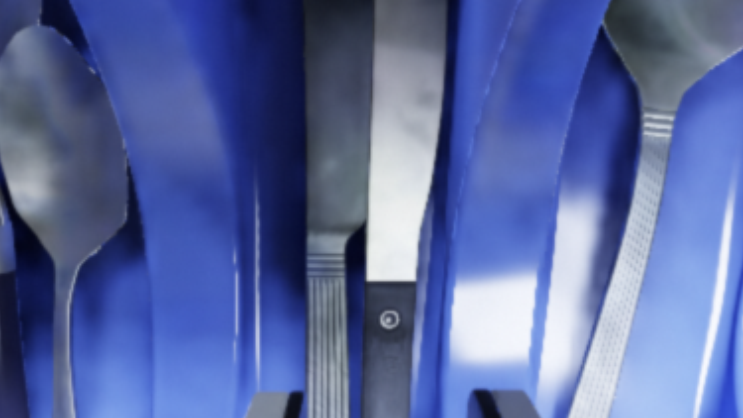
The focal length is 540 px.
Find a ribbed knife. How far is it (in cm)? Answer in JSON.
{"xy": [343, 46], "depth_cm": 11.0}
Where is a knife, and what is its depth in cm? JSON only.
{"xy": [399, 80], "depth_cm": 11.0}
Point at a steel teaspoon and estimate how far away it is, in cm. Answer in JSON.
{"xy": [64, 127], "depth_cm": 11.4}
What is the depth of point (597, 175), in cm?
12.1
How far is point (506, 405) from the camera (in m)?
0.06
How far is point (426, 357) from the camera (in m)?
0.13
